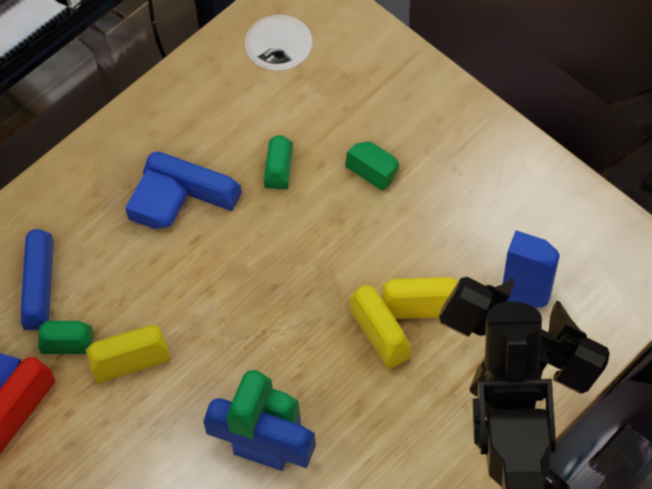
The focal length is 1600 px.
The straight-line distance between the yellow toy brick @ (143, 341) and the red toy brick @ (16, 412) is 0.2m.
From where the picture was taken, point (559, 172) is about 2.1m away.
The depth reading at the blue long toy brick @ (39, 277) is 2.0m.
